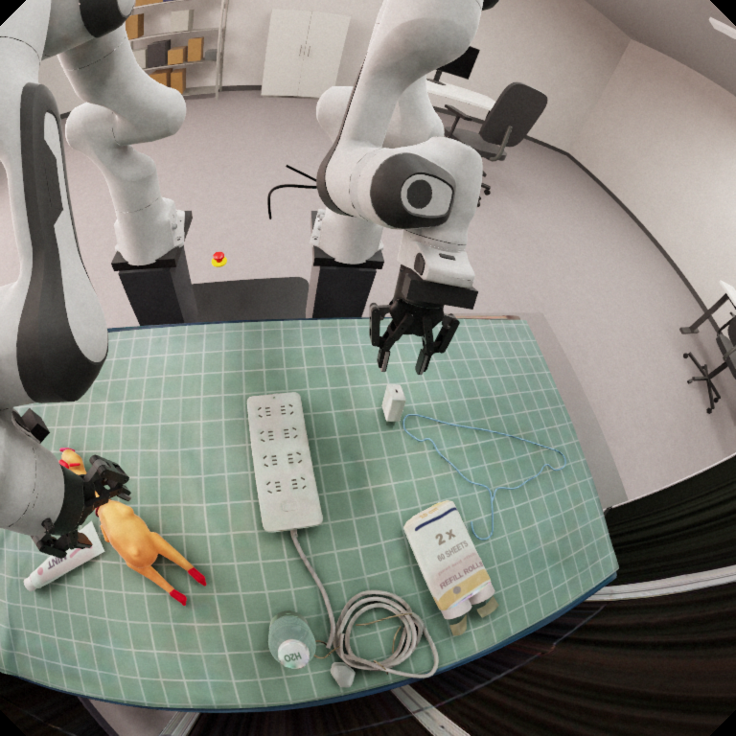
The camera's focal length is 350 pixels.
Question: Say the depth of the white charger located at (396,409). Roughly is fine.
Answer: In this image, the depth of the white charger located at (396,409) is roughly 0.58 m.

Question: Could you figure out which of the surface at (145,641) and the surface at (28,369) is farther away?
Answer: In terms of distance to the camera, between the surface at (145,641) and the surface at (28,369) the larger belongs to the surface at (145,641).

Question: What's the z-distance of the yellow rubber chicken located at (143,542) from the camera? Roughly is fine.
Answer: From where the picture was taken, the yellow rubber chicken located at (143,542) is about 0.37 m away.

